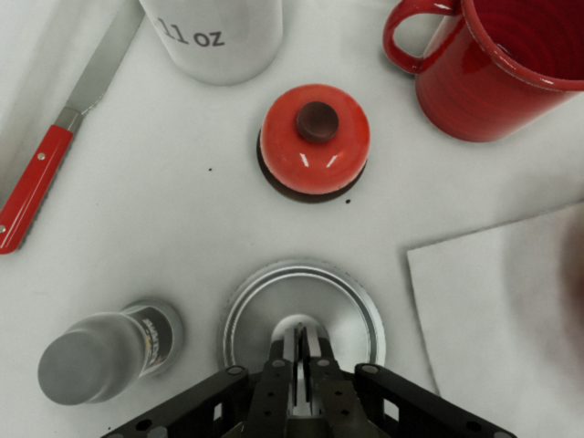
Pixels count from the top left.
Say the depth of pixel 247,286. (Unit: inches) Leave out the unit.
7.8

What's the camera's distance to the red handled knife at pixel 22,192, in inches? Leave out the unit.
8.1

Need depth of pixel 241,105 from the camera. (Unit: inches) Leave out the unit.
8.8

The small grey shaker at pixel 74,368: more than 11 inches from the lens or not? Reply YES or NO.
NO

